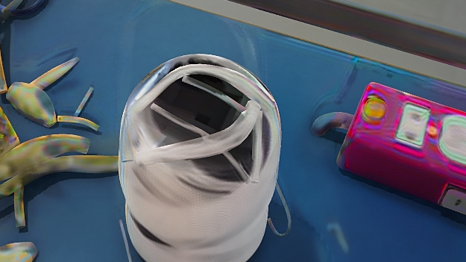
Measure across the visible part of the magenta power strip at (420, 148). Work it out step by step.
Physical size ~ 5.9 cm
Opposite edges: (406, 193), (436, 103)
Size in pixels = sqrt((436 - 406)**2 + (193 - 103)**2) = 95 px
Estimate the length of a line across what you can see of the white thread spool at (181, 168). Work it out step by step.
Physical size ~ 7.1 cm
Opposite edges: (118, 162), (277, 178)
Size in pixels = sqrt((277 - 118)**2 + (178 - 162)**2) = 160 px
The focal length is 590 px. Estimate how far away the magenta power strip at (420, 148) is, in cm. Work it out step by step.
Depth = focal length * physical size / size in pixels = 590 * 5.9 / 95 = 36.6 cm
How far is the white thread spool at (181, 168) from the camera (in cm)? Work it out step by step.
Depth = focal length * physical size / size in pixels = 590 * 7.1 / 160 = 26.2 cm
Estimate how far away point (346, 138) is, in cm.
34.3
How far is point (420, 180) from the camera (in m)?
0.338
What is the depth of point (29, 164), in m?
0.328
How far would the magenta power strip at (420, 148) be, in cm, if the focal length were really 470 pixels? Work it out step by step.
Depth = focal length * physical size / size in pixels = 470 * 5.9 / 95 = 29.2 cm
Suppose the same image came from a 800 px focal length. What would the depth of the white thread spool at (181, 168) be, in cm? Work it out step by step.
Depth = focal length * physical size / size in pixels = 800 * 7.1 / 160 = 35.5 cm
